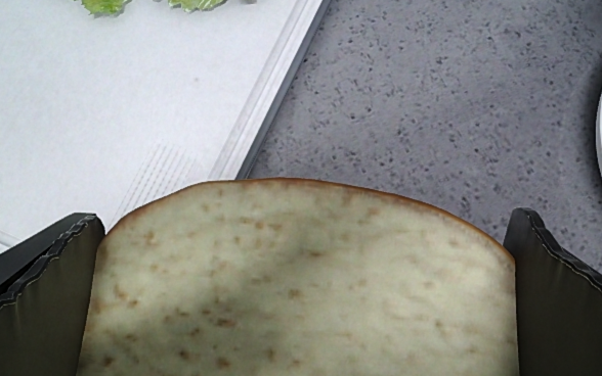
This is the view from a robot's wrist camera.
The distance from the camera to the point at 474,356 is 117mm.
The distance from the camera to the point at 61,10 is 302mm.
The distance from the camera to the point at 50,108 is 290mm.
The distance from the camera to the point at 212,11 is 305mm.
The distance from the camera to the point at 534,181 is 296mm.
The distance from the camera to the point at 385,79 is 308mm.
